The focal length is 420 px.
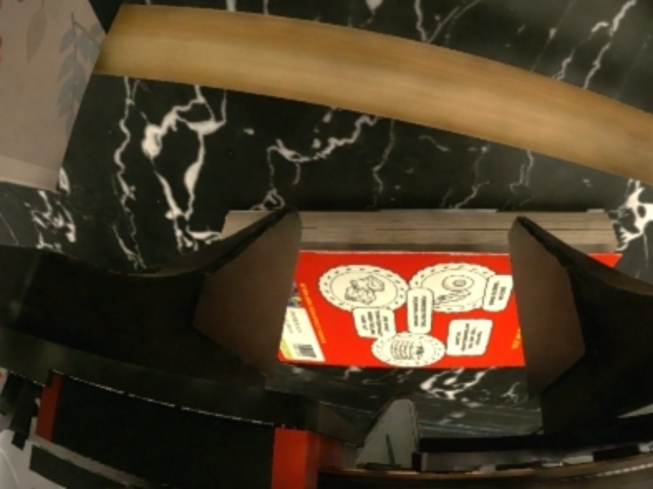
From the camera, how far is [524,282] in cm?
12.4

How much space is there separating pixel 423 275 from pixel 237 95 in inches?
4.76

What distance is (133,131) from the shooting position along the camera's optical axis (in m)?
0.197

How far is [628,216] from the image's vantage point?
0.578ft

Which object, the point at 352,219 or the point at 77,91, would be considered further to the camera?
the point at 352,219

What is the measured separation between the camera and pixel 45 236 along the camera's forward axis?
282 millimetres

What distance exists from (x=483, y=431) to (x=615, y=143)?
0.426 metres

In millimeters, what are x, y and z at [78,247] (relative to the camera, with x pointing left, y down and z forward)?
(190, 6, 281)

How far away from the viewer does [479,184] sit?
0.182m

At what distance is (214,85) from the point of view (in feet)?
0.235

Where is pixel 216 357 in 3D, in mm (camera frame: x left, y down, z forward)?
(28, 28, 99)

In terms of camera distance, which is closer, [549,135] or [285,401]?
[285,401]

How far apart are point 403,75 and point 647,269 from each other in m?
0.232

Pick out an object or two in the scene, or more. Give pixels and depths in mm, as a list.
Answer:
- wooden shelf rack (461,98): 63 mm

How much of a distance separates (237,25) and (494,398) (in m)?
0.364

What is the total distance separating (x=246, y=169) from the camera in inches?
7.92

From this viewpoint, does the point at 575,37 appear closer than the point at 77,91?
No

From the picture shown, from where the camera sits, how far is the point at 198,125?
0.615 ft
